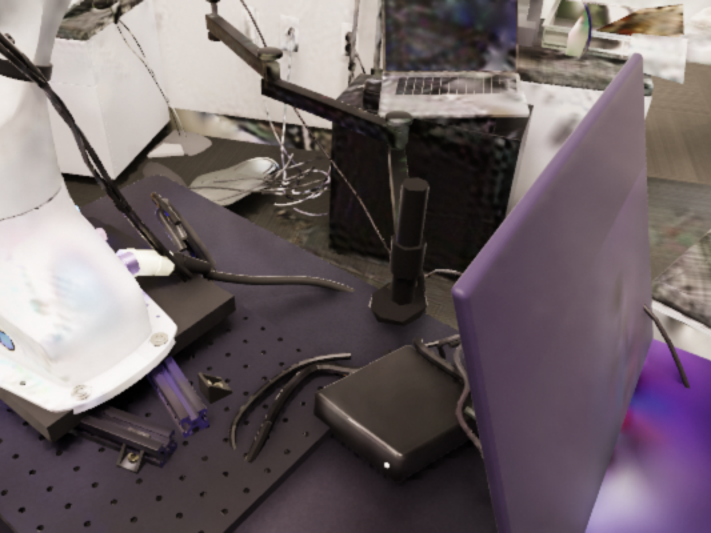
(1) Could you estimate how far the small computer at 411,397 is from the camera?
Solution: approximately 0.63 m
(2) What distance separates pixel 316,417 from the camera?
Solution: approximately 0.64 m
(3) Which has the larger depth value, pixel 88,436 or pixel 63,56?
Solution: pixel 63,56
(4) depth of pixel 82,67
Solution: approximately 2.14 m
